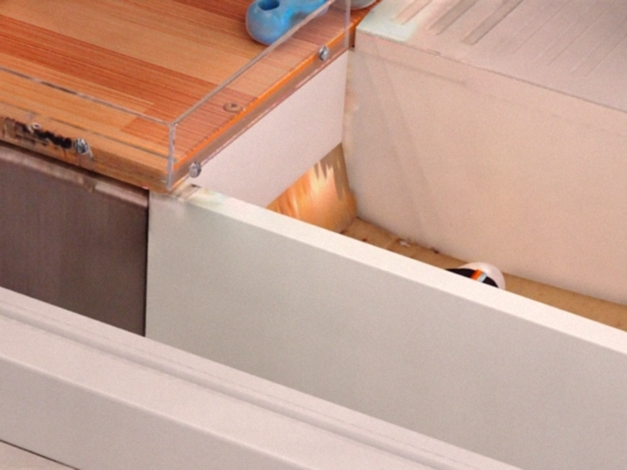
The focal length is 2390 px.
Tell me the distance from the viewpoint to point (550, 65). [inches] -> 43.4
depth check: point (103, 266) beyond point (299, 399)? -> yep
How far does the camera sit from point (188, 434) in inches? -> 33.9
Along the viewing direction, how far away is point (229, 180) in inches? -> 41.7
